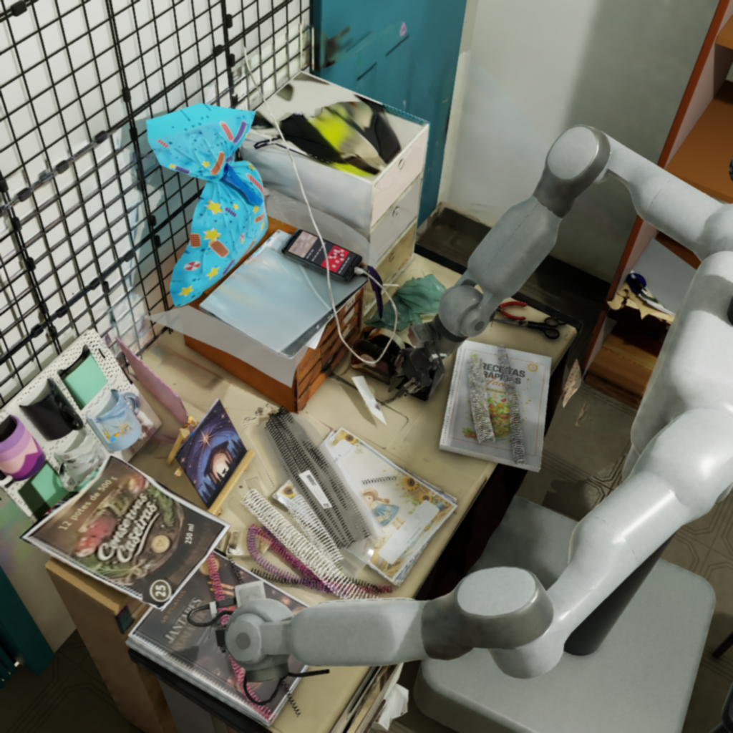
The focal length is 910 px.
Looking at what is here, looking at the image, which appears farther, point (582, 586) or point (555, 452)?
point (555, 452)

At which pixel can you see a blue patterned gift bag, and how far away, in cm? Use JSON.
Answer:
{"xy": [220, 233], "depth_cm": 172.6}

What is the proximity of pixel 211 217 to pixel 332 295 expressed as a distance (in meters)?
0.290

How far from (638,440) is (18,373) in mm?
1091

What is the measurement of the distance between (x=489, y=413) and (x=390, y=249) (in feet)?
1.444

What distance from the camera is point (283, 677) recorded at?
1.213 m

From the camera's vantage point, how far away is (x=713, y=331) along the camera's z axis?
1264mm

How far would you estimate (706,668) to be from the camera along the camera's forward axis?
2392 millimetres

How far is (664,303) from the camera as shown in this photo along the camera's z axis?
260.8 centimetres

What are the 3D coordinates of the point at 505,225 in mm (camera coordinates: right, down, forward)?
(253, -257, 1660)

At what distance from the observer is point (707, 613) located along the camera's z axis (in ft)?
7.227

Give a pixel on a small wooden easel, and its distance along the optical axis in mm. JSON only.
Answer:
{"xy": [223, 494], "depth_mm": 1774}

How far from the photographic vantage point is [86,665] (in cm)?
231.6

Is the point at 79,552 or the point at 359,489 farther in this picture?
the point at 359,489

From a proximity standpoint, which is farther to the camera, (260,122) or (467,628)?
(260,122)

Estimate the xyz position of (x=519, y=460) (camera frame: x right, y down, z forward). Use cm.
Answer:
(31.2, 19.2, 185.5)

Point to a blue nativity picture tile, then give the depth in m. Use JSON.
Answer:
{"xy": [224, 453], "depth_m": 1.777}

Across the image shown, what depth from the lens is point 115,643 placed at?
169.8cm

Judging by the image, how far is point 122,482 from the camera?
1.673 m

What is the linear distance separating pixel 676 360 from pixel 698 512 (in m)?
0.214
